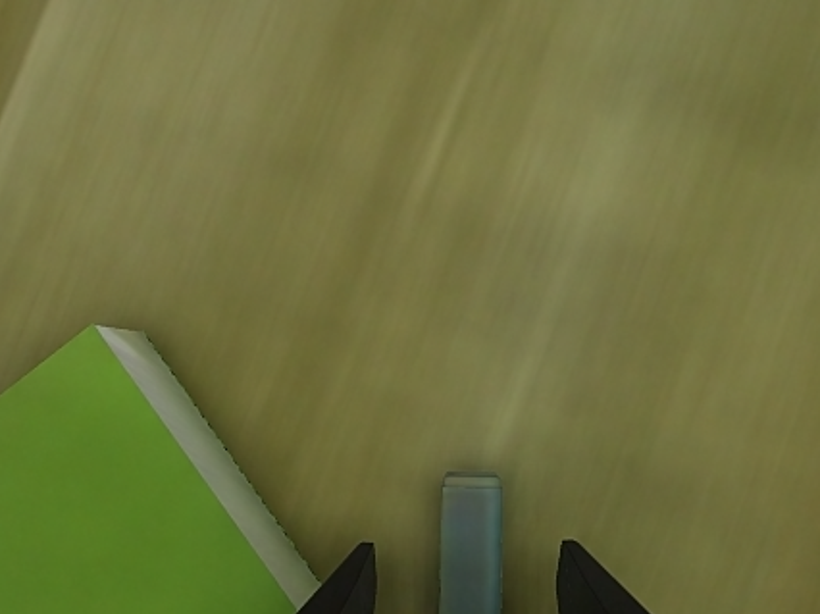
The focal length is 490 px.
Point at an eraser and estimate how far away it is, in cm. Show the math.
Pixel: (478, 589)
Endpoints: (440, 572), (501, 572)
Size in pixels = 501 - 440 = 61 px
True size: about 1.6 cm
Depth = focal length * true size / size in pixels = 490 * 1.6 / 61 = 12.9 cm
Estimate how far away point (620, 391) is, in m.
0.136
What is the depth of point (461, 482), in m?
0.127
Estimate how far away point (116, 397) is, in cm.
12.1
